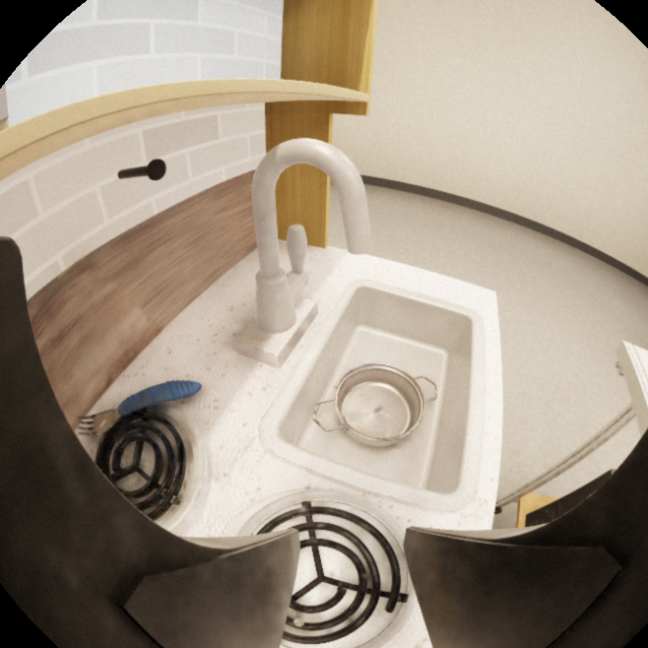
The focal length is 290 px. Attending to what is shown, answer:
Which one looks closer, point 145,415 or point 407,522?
point 407,522

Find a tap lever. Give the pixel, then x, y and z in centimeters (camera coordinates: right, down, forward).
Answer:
[295,240], at (-2.9, -8.3, 28.2)

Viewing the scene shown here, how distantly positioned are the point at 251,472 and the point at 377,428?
15.1cm

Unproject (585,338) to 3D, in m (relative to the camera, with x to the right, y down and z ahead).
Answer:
(1.503, 0.065, 1.188)

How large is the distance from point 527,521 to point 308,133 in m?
0.90

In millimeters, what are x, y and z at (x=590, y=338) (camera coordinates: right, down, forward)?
(1558, 65, 1188)

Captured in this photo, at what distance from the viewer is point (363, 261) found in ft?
1.41

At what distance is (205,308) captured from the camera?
34.4 cm

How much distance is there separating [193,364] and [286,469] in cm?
14.7

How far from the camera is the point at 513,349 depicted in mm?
1129

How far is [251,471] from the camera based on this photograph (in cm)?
20.0

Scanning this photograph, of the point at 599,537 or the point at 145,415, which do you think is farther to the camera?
the point at 145,415

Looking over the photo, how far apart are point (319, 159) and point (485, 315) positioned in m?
0.29

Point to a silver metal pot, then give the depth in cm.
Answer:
[366,390], 33.6 cm

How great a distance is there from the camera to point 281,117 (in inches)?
13.33

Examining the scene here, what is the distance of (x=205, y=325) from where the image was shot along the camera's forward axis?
32.1 centimetres

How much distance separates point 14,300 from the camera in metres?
0.01

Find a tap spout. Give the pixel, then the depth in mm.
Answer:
[353, 209], 184 mm

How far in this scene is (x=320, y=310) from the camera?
34.2 centimetres
